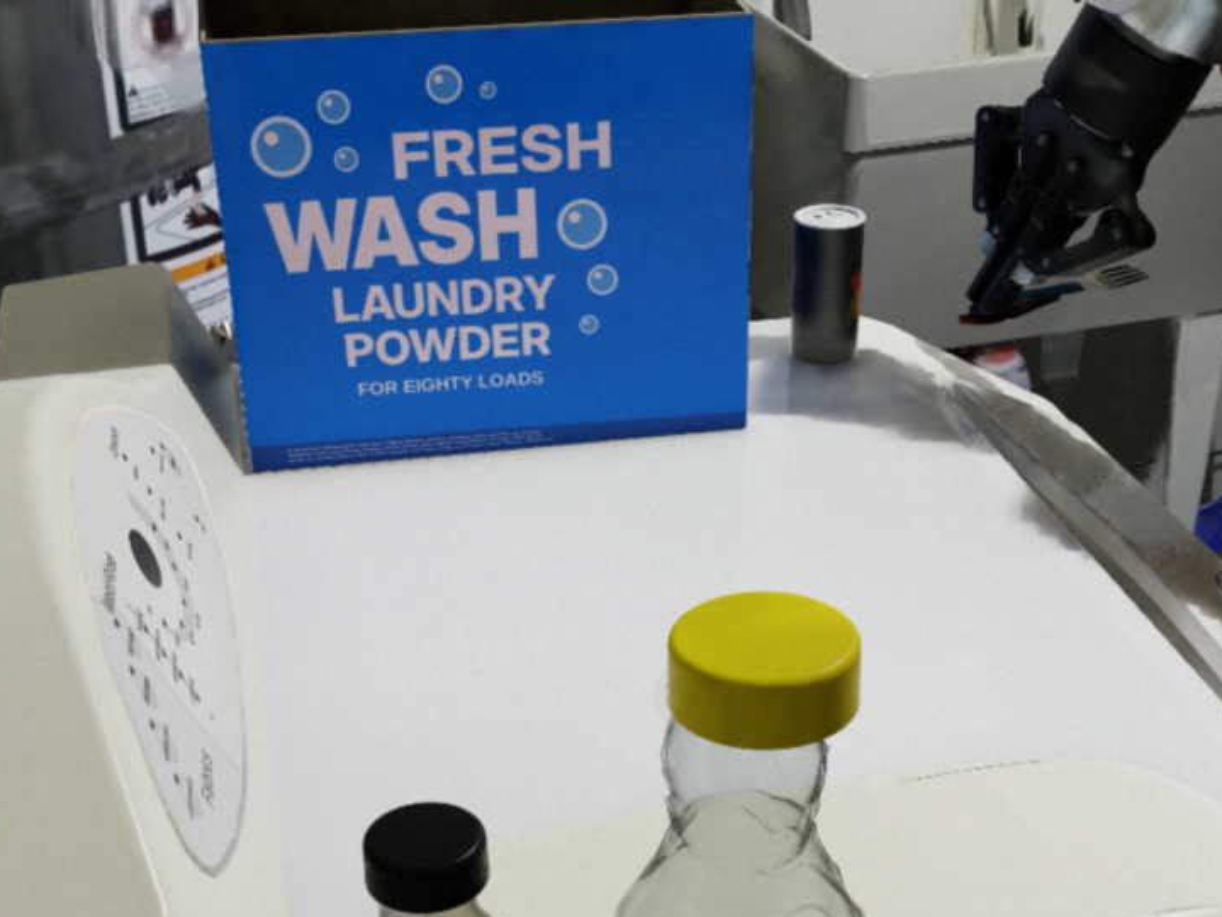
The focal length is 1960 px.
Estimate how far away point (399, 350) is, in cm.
105.9
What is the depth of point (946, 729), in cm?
84.3
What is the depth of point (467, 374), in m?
1.072
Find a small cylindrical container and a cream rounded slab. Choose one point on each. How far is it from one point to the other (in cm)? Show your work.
Small cylindrical container: at (810, 342), depth ~ 118.8 cm
Cream rounded slab: at (951, 887), depth ~ 73.5 cm
Offset in the image plane ~ 27.7 cm
Depth offset = 118.8 - 73.5 = 45.3 cm
Total distance = sqrt(offset in the image plane**2 + depth offset**2) = sqrt(27.7**2 + 45.3**2) = 53.1 cm
